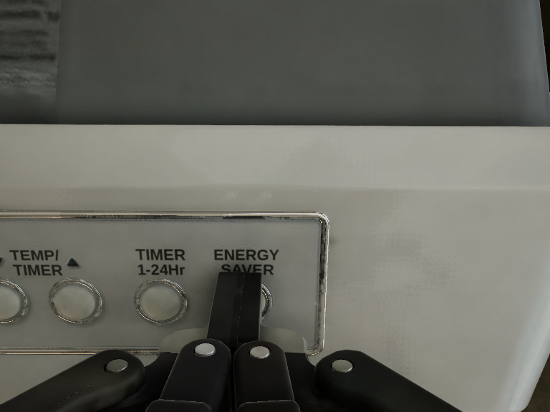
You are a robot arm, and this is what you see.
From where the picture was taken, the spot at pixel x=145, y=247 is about 0.181 m away.
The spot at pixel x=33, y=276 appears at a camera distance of 0.185 m.
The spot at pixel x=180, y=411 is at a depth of 0.116 m.
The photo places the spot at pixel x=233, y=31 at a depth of 0.186 m.
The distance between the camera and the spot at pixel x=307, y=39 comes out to 0.186 m.
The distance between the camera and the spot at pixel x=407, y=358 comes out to 0.198 m.
